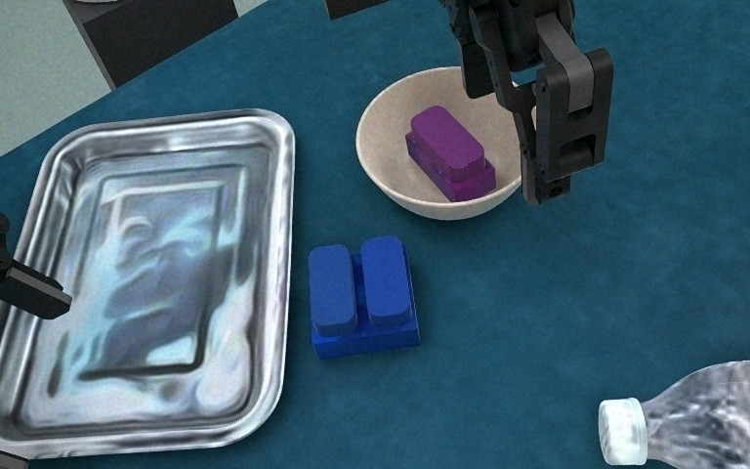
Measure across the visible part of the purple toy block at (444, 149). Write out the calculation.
Actual size ≈ 6.8 cm
Edge pixels: (415, 116), (484, 194)
Apparent size = √((484 − 415)² + (194 − 116)²) = 104 px
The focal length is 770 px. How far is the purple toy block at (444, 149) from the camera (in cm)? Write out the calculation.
Distance from the camera = focal length × actual size / apparent size = 770 × 6.8 / 104 = 50.3 cm
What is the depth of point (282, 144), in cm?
54.8
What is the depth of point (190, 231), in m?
0.533
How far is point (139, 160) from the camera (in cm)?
57.9
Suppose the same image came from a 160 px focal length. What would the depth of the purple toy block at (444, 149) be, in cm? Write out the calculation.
Distance from the camera = focal length × actual size / apparent size = 160 × 6.8 / 104 = 10.5 cm
